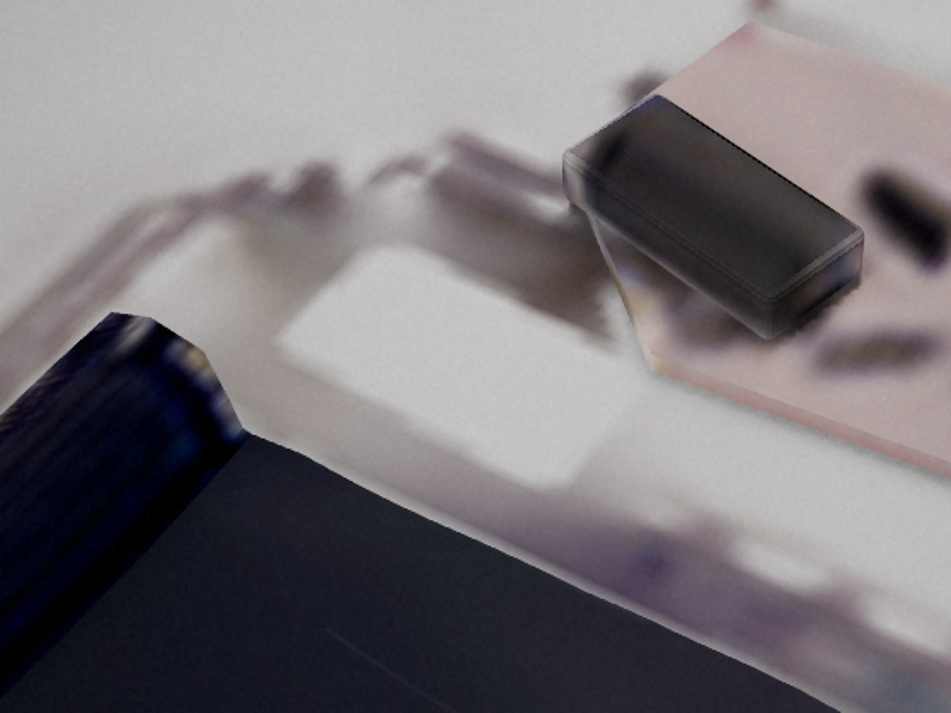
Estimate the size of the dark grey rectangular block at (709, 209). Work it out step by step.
Real span ≈ 11.7 cm
Edges: (597, 129), (830, 296)
Apparent span = √((830 - 597)² + (296 - 129)²) = 287 px
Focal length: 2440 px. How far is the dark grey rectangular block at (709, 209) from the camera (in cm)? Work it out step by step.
Depth = focal length × real span / apparent span = 2440 × 11.7 / 287 = 99.5 cm
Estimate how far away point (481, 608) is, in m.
0.81
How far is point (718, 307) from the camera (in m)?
0.93
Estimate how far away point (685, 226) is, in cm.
92.5
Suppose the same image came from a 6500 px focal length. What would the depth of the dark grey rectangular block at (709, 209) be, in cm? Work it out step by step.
Depth = focal length × real span / apparent span = 6500 × 11.7 / 287 = 265.0 cm
